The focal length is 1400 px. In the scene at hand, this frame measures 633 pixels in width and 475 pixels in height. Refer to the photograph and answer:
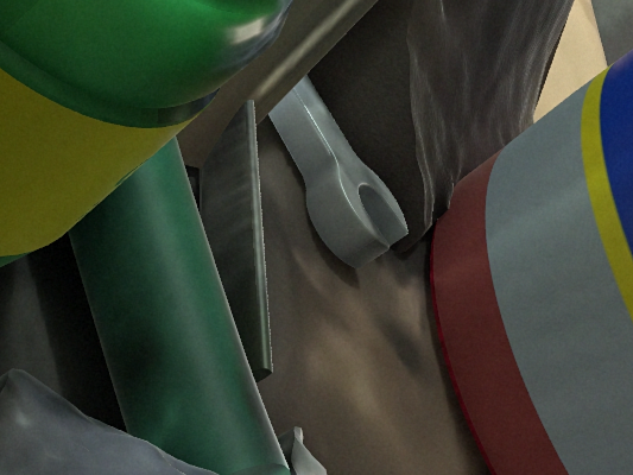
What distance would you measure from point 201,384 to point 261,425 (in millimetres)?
15

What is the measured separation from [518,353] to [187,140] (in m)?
0.108

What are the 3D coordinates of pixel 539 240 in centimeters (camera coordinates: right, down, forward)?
(6.1, 0.1, 38.4)

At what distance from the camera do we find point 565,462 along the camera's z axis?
37.3 cm

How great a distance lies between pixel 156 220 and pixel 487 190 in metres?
0.154

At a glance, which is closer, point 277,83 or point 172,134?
point 172,134

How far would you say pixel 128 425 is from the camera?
27.8 centimetres

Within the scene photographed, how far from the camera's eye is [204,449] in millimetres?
266

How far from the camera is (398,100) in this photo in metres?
0.411

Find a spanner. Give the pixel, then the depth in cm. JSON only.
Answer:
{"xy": [362, 220], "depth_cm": 37.9}

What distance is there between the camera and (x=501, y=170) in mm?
420

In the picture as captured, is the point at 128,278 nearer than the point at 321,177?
Yes

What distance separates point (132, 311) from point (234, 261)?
0.053 m

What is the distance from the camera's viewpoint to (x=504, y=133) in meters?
0.488

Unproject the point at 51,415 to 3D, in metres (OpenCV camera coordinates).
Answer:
(-0.048, 0.032, 0.252)

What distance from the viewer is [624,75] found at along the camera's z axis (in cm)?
39.9

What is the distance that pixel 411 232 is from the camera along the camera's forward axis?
41.0cm

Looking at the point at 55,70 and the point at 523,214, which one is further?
the point at 523,214
